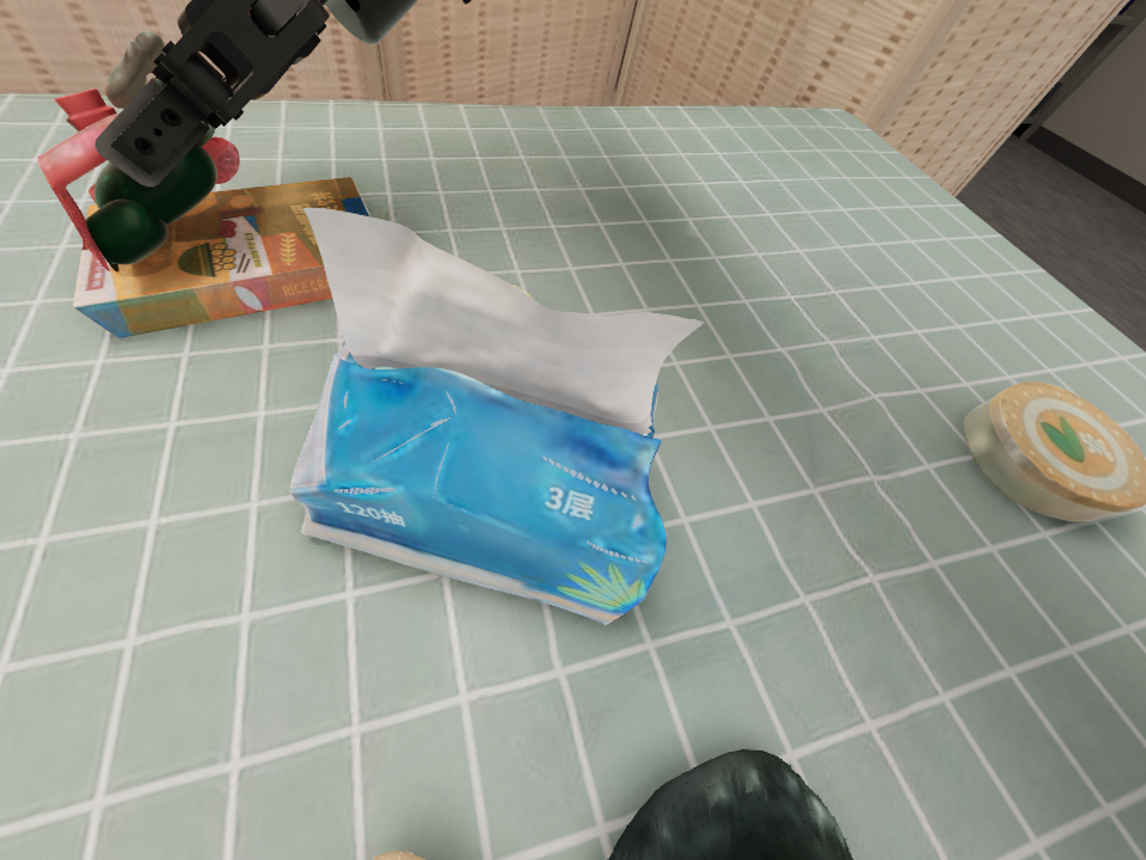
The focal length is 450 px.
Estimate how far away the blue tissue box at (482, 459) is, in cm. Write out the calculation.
Physical size ≈ 12.4 cm
Endpoints: (317, 410), (658, 511)
Size in pixels = √((658 - 317)² + (511 - 410)²) = 356 px
Depth = focal length × physical size / size in pixels = 450 × 12.4 / 356 = 15.7 cm
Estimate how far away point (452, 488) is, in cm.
14.7
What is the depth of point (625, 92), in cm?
91.6
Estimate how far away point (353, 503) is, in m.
0.163
